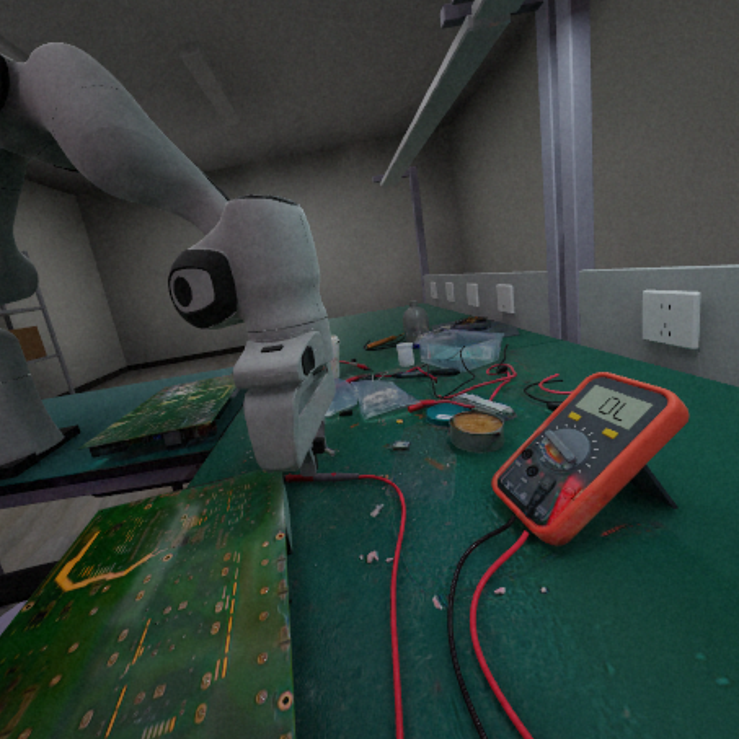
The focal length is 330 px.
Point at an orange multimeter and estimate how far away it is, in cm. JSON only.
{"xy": [596, 446], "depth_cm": 26.7}
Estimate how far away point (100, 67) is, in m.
0.404
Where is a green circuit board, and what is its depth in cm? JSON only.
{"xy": [155, 421], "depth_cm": 60.5}
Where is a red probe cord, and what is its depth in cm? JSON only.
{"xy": [509, 552], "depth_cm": 24.7}
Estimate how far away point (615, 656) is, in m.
0.189
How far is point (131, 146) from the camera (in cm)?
38.6
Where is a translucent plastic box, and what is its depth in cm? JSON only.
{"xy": [475, 349], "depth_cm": 70.6}
